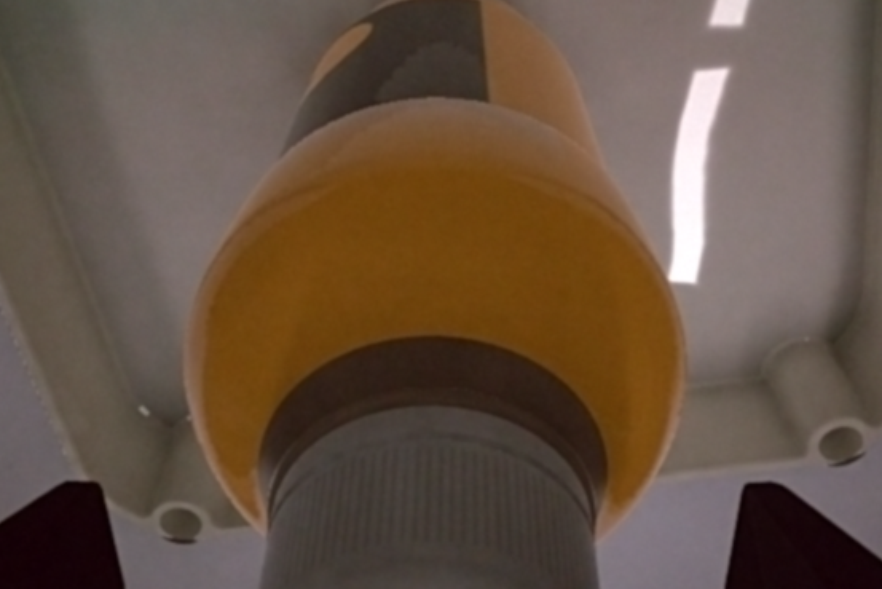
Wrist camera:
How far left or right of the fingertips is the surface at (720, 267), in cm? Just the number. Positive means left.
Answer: -6.7
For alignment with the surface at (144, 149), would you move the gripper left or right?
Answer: left
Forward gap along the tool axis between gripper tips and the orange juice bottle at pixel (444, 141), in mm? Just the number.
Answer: 38
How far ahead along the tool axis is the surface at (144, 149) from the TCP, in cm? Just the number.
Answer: 14.7
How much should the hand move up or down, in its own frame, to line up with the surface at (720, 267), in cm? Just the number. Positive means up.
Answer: -5.9
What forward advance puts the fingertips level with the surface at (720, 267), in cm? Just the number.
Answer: 14.8
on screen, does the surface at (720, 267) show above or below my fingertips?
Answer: above
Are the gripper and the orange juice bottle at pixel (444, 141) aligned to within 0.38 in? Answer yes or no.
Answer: no
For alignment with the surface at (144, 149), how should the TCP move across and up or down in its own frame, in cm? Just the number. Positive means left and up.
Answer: (7.0, -2.7)
